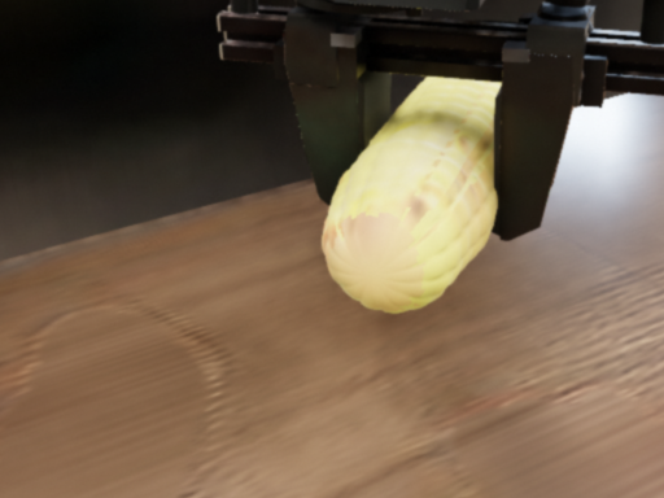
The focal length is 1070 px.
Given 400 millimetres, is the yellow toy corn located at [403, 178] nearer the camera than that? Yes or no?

yes

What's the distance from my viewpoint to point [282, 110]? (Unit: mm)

545 millimetres

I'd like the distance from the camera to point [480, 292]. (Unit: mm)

338 millimetres

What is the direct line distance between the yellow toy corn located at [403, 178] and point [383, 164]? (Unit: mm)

8 millimetres

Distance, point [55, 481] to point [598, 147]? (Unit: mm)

257 millimetres

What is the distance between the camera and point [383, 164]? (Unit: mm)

217 millimetres

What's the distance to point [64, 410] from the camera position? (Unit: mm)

294 millimetres

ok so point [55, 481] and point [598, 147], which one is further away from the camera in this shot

point [598, 147]

